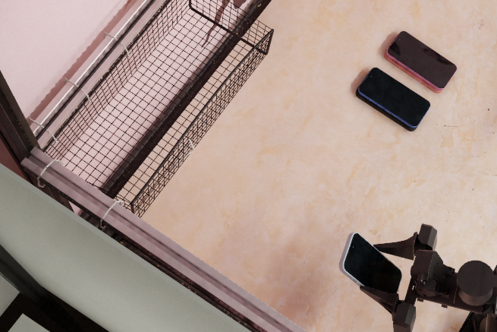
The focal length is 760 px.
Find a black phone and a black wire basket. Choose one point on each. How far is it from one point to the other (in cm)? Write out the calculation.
Black phone: pixel (381, 90), depth ≈ 159.0 cm
Black wire basket: pixel (251, 51), depth ≈ 114.2 cm
Gap across the image ≈ 23.1 cm
Depth gap = 159.0 - 114.2 = 44.8 cm
Straight-line distance = sqrt(gap across the image^2 + depth gap^2) = sqrt(23.1^2 + 44.8^2) = 50.4 cm
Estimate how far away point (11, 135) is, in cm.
92.8
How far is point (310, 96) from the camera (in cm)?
159.0
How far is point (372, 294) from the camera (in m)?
1.26
